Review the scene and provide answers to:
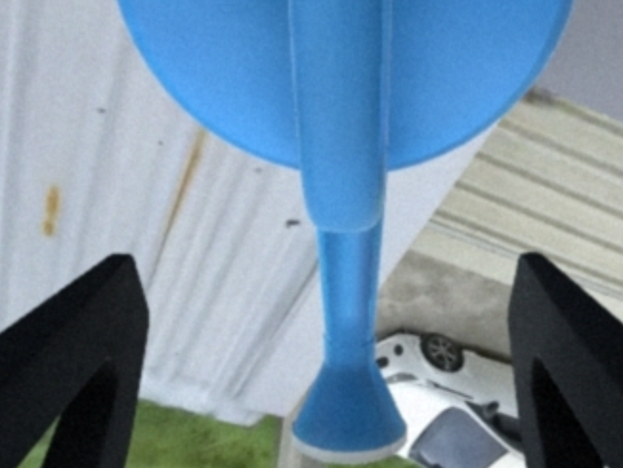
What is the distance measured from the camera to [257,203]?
5.526 feet

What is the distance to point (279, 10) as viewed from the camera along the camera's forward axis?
0.18m

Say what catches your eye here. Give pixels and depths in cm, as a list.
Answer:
- blue watering can (278, 18): 17.9 cm

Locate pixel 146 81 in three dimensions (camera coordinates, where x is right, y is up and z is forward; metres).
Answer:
(-0.349, 0.326, 1.448)

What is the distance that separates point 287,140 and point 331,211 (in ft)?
0.17

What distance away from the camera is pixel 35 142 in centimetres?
160.7

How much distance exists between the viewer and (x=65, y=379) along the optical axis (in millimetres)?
78

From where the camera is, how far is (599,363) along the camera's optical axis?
0.07 meters

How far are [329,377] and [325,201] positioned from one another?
0.511 feet

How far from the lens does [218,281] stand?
192.1 cm

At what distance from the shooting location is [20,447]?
0.226 ft

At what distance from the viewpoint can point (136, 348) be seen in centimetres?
10.0

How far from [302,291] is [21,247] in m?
0.77

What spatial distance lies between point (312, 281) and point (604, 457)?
1802mm

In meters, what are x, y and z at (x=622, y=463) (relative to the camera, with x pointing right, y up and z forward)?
(0.029, -0.021, 0.061)
